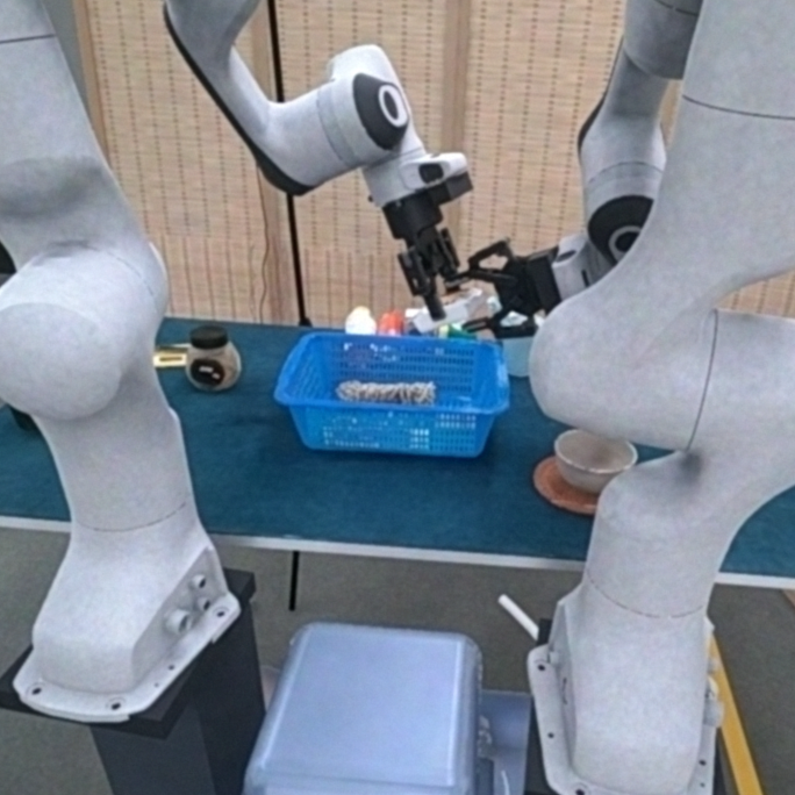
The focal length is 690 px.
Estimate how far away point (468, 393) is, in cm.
123.2
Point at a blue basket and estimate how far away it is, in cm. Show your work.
Location: (298, 389)
Opposite edges: (276, 387), (508, 400)
Size in pixels = √((508 − 276)² + (400 − 387)²) = 232 px
Physical size ≈ 34.6 cm
Depth = focal length × physical size / size in pixels = 690 × 34.6 / 232 = 102.9 cm
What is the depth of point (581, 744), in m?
0.573
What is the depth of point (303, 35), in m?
1.733
